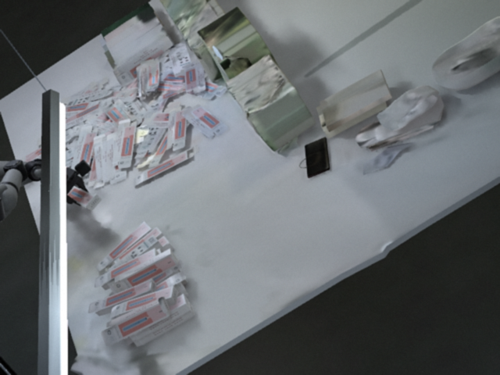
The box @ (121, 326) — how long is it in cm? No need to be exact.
Around 21 centimeters long.
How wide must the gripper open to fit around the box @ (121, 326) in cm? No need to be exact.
Something like 6 centimeters.
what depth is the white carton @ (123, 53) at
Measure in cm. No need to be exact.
That's 497 centimeters.
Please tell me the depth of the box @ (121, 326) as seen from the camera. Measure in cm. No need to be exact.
About 367 centimeters from the camera.
